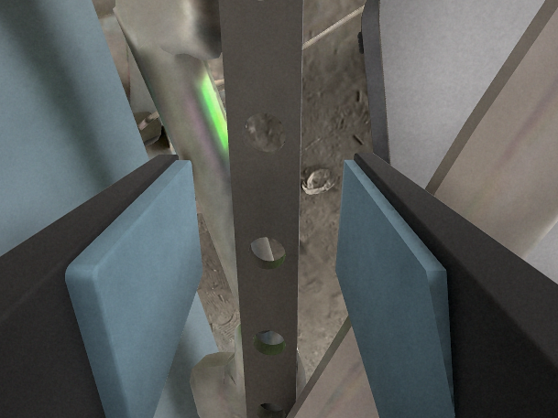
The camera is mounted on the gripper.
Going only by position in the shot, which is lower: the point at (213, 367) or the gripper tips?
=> The point at (213, 367).
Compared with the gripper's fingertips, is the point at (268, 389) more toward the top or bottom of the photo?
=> Bottom.
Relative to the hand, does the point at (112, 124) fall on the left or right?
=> Left.
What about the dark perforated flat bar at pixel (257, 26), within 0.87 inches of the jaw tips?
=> No.
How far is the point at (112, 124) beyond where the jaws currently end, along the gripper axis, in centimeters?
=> Approx. 7.0 centimeters.
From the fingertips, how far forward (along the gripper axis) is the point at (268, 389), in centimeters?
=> Approx. 1.7 centimeters.
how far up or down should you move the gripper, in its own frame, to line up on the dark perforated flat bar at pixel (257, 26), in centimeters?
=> 4.1 centimeters up.
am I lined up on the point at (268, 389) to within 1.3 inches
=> No.
